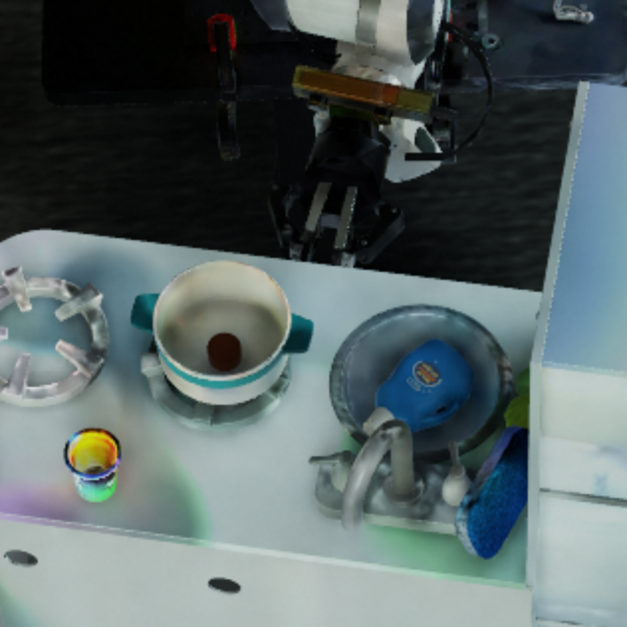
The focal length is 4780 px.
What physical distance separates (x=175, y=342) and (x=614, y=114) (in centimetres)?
52.2

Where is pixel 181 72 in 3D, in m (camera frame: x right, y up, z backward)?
(-0.135, 0.247, -4.893)

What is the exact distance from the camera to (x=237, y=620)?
4.39m

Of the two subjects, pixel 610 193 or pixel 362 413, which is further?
pixel 362 413

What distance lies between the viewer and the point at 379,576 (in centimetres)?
427.1

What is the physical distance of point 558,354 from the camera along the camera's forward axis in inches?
154.34

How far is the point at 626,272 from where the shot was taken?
395.8 centimetres

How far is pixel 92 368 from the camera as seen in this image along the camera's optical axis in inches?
170.58

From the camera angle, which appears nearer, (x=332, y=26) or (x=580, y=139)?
(x=580, y=139)

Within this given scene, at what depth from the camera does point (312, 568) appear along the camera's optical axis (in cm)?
428.0

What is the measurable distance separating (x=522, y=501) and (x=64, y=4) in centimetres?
94.6

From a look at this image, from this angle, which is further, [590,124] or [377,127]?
[377,127]

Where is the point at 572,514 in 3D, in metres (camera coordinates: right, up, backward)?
(0.224, -0.174, -4.139)

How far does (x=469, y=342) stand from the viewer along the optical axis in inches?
172.62

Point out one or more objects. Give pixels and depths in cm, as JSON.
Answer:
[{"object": "white pot", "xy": [270, 322], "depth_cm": 434.8}, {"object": "blue sponge", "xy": [502, 493], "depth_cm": 423.3}, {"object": "small cup", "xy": [98, 469], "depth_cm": 430.6}]

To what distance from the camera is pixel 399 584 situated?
4.28 m

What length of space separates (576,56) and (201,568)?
835 mm

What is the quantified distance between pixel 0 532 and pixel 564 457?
0.57m
